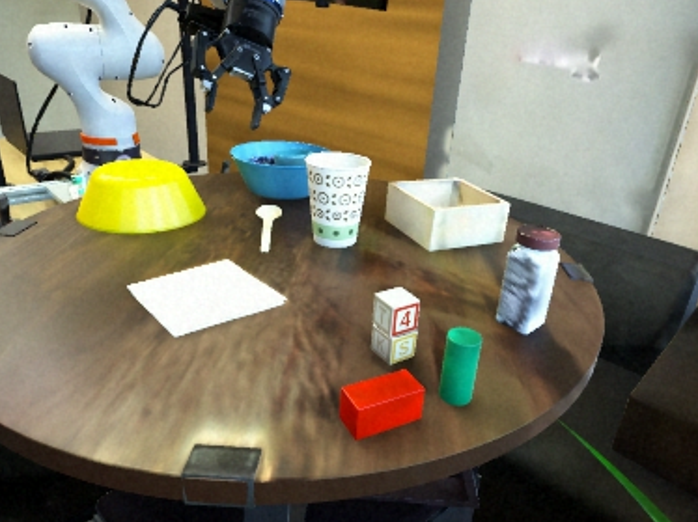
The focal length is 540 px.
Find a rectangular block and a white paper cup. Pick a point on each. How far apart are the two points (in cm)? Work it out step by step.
Rectangular block: at (402, 398), depth ~ 40.8 cm
White paper cup: at (346, 170), depth ~ 66.9 cm
Offset in the image plane ~ 22.9 cm
Depth offset = 66.9 - 40.8 = 26.1 cm
Total distance = sqrt(offset in the image plane**2 + depth offset**2) = sqrt(22.9**2 + 26.1**2) = 34.7 cm
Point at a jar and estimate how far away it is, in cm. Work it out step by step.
Location: (521, 312)
Edge pixels: (518, 331), (535, 249)
Span in the image = sqrt((535 - 518)**2 + (331 - 249)**2) = 84 px
Actual span ~ 9.0 cm
Depth = focal length * actual span / span in the image = 540 * 9.0 / 84 = 57.9 cm
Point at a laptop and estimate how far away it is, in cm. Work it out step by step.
Location: (10, 97)
Edge pixels: (0, 73), (20, 152)
Span in the image = sqrt((20 - 0)**2 + (152 - 73)**2) = 81 px
Actual span ~ 23.7 cm
Depth = focal length * actual span / span in the image = 540 * 23.7 / 81 = 158.0 cm
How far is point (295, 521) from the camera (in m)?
0.813
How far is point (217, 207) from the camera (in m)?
0.830
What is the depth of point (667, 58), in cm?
181.0
